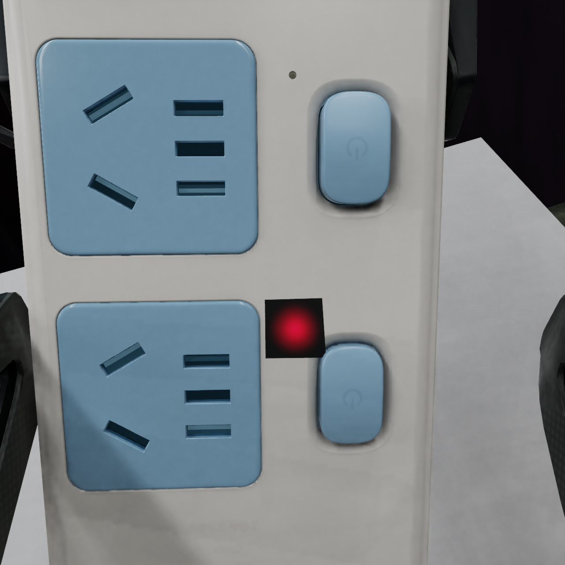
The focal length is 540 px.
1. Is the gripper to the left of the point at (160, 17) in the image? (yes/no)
No
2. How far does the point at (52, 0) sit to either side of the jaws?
Left by 3.6 centimeters
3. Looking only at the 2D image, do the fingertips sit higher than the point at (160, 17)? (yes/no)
No
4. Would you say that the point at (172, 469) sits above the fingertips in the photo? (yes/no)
No
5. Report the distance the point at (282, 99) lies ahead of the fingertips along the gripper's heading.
1.6 centimeters
